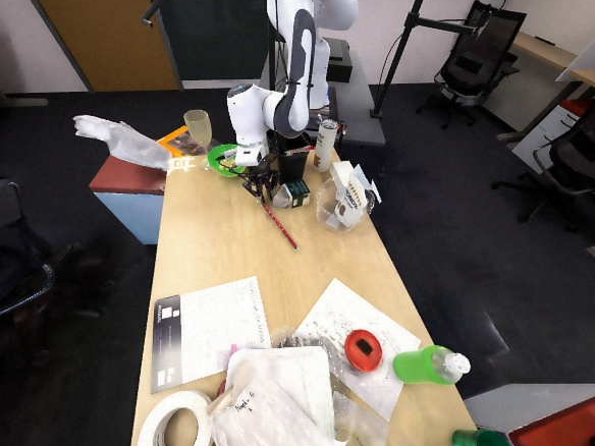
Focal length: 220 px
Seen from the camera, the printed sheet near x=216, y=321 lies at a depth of 57.7 centimeters.
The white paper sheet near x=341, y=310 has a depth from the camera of 62.5 centimeters.
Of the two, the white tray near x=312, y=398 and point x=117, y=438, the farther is point x=117, y=438.
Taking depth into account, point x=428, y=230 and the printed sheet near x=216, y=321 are 175.4 centimeters apart.
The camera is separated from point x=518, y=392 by 99.9 centimeters.
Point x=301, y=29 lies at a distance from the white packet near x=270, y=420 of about 79.8 centimeters.
